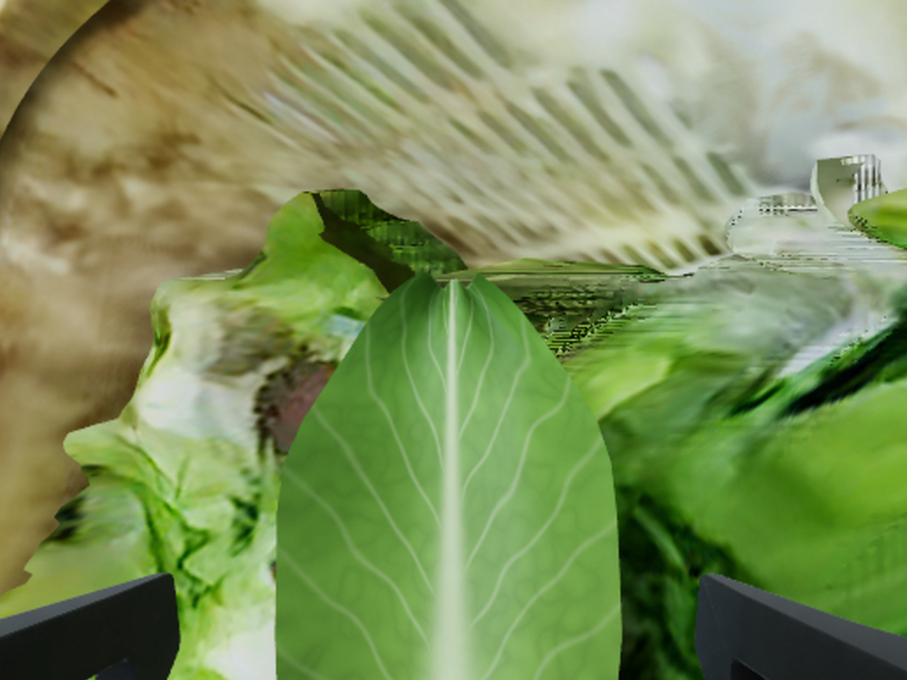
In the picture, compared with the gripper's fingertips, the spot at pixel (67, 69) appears higher.
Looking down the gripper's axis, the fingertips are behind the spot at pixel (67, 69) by 5 in.
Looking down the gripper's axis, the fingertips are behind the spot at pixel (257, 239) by 7 in.
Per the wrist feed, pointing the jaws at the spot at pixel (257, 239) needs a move up.
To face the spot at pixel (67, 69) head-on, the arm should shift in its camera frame up.
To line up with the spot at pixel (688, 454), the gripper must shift right.
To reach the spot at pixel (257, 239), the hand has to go left.
